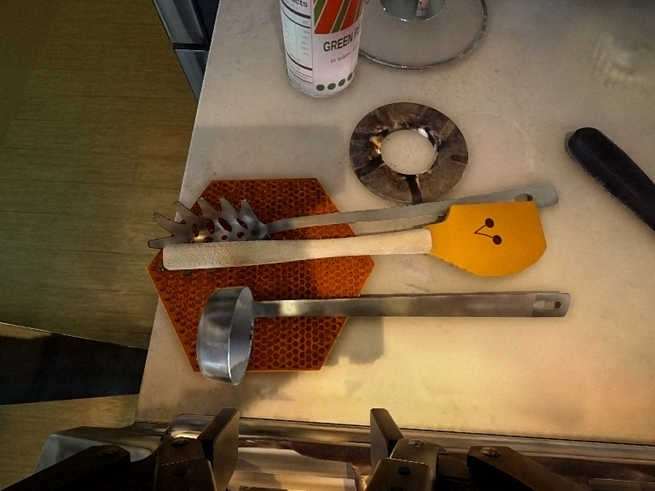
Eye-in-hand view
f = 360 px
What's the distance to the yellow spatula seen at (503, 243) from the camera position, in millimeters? about 313 millimeters
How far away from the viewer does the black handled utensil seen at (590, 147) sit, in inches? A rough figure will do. about 13 inches
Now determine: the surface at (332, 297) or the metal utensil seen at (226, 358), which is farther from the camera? the surface at (332, 297)
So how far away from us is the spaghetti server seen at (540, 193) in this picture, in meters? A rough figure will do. about 0.33 meters
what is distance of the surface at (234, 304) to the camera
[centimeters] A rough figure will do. about 23 centimeters
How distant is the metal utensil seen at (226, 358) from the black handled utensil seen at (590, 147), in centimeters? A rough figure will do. about 36 centimeters
